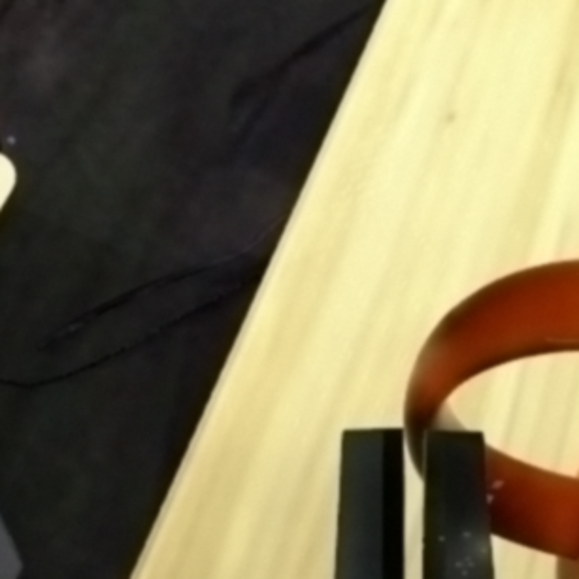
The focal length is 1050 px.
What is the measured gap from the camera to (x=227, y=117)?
4.747 ft

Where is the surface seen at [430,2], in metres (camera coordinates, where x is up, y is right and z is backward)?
(0.080, 0.039, -0.282)

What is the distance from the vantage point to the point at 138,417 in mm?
1283

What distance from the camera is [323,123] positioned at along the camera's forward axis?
1.46 metres

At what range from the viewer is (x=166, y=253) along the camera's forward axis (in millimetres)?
1363

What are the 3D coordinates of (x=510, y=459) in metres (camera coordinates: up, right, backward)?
(-0.024, 0.031, -0.150)

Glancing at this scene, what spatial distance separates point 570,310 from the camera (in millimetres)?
107

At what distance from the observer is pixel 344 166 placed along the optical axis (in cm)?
26.0

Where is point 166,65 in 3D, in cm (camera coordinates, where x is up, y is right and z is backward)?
(31.7, -17.1, -146.9)

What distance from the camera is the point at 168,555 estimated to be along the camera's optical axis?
22.2 centimetres

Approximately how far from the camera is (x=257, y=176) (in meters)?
1.42

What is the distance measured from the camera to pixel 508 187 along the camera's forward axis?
0.860 feet
